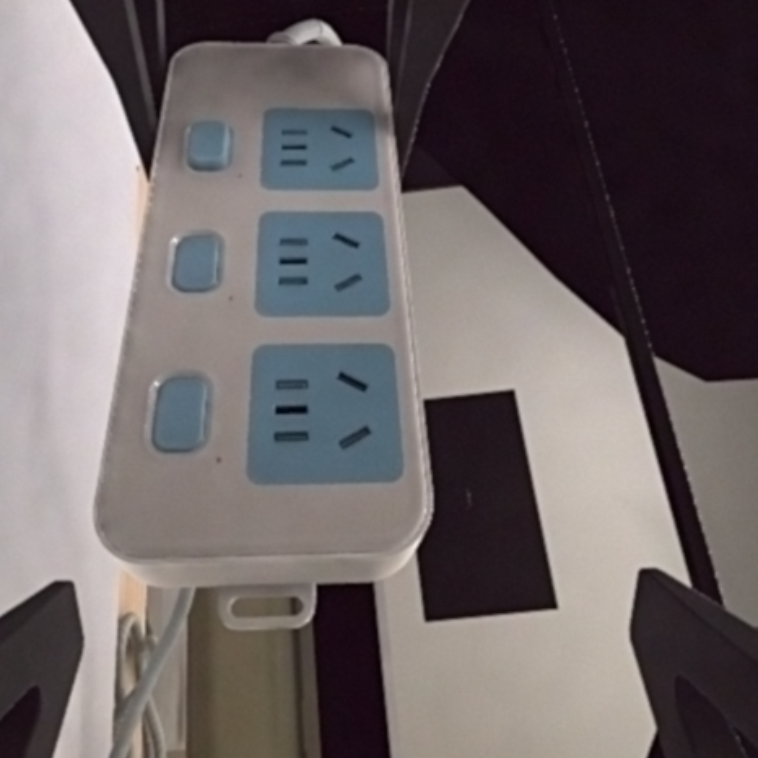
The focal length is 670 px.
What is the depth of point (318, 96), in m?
0.21
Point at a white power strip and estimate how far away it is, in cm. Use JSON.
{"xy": [226, 357], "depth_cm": 15.9}
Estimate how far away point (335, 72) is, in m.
0.22
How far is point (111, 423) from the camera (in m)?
0.15
